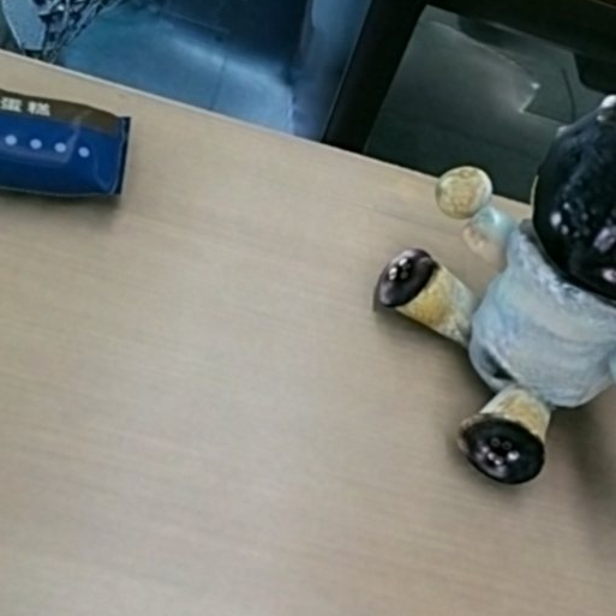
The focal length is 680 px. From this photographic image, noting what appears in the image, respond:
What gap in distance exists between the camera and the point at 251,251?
0.337m

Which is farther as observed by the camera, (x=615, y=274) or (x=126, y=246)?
(x=126, y=246)

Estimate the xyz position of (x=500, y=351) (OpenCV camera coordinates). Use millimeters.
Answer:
(82, 18, 294)

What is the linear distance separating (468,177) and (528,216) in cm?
13.0

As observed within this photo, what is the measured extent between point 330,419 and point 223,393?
0.152 feet

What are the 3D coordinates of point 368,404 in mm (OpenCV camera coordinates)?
(26, 41, 301)

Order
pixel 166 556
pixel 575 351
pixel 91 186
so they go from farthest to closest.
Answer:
1. pixel 91 186
2. pixel 575 351
3. pixel 166 556

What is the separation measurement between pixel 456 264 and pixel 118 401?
19.5cm

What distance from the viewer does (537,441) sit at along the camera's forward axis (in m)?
0.274

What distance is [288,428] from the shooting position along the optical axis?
0.283 m

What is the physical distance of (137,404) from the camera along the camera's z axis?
0.271m

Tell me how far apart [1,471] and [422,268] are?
0.635 feet

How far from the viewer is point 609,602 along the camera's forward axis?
0.902ft

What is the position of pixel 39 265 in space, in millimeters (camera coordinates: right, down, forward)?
(-119, -19, 298)

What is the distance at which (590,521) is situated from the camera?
29.5 centimetres

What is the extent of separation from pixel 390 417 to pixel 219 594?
104mm

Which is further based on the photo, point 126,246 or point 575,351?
point 126,246

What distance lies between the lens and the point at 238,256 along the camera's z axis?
33.3 centimetres

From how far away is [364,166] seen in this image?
15.83 inches

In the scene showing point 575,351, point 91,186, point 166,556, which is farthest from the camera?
point 91,186

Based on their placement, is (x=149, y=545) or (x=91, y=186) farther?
(x=91, y=186)

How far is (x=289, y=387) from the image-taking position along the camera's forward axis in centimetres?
29.5

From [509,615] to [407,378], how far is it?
0.102m
